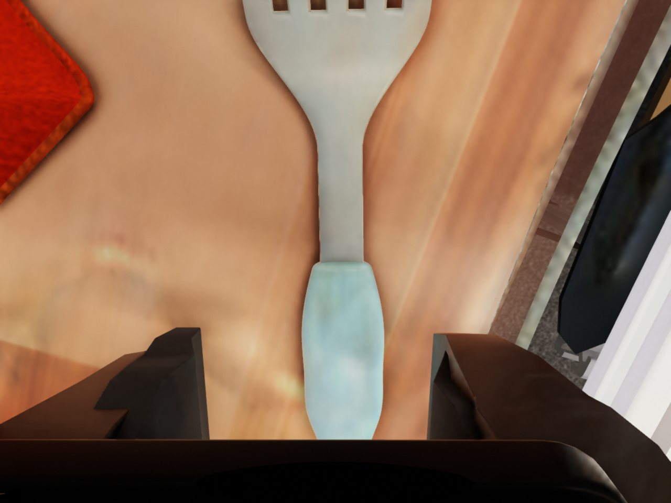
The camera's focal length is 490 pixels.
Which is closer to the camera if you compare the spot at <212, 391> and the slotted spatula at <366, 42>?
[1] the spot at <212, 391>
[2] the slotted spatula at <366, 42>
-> 2
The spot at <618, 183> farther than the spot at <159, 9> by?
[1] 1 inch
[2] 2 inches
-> 1
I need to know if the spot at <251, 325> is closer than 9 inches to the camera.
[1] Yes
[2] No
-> 1
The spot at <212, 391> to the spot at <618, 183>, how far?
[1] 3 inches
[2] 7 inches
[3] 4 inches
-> 3
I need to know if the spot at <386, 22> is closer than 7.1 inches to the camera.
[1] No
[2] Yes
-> 2
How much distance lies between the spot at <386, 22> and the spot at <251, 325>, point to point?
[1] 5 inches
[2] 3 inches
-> 2
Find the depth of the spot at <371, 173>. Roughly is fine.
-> 4 inches
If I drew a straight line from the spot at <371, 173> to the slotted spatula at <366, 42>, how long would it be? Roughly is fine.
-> 1 inch
